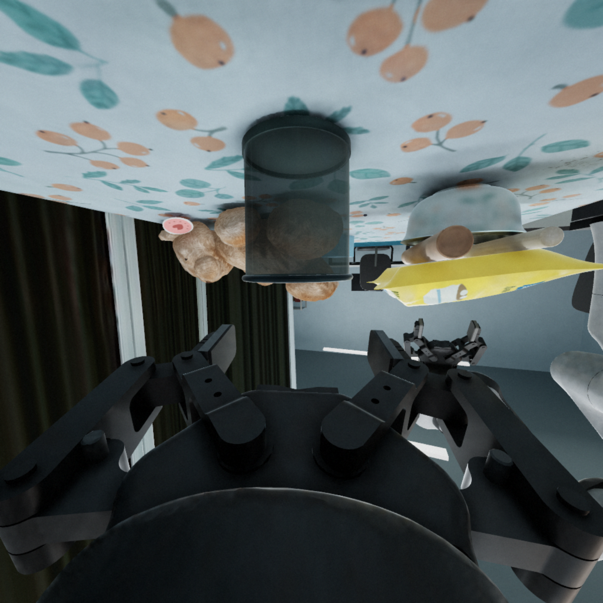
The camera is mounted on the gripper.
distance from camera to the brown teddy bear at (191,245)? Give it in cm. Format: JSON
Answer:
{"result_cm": 42.3}
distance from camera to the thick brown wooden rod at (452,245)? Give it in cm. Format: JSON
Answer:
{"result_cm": 19.4}
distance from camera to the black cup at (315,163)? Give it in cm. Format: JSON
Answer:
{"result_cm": 14.8}
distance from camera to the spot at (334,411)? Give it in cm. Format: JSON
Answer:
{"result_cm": 6.6}
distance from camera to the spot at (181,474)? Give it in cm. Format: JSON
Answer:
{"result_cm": 5.6}
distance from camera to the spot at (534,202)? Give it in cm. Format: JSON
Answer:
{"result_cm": 34.8}
